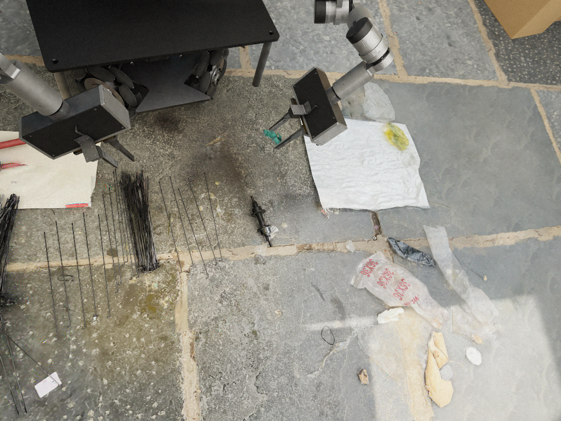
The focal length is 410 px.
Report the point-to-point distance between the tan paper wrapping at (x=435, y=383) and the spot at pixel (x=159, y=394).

69.7 centimeters

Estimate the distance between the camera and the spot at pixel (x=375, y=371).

105.1 centimeters

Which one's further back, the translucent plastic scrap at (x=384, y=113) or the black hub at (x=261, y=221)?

the translucent plastic scrap

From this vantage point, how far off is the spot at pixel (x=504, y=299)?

123.4 centimeters

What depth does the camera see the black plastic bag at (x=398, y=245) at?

120.3 centimeters

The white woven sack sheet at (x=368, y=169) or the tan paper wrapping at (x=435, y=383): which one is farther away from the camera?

the white woven sack sheet

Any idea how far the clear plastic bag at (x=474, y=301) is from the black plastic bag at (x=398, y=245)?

26.3 centimeters

